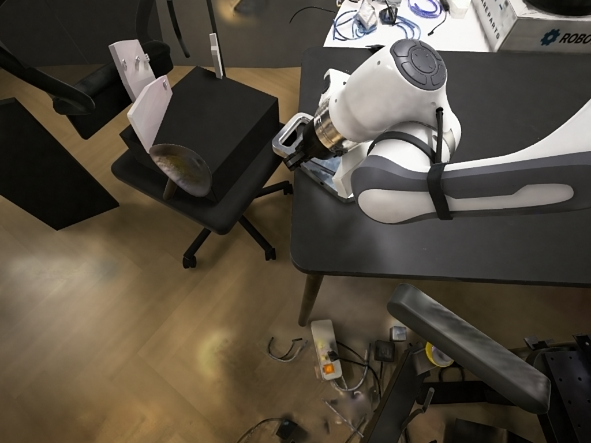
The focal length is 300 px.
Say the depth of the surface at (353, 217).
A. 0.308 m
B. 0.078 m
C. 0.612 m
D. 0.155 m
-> C
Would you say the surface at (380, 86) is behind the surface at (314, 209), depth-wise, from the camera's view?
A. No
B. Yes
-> A
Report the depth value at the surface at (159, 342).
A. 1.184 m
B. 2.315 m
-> A
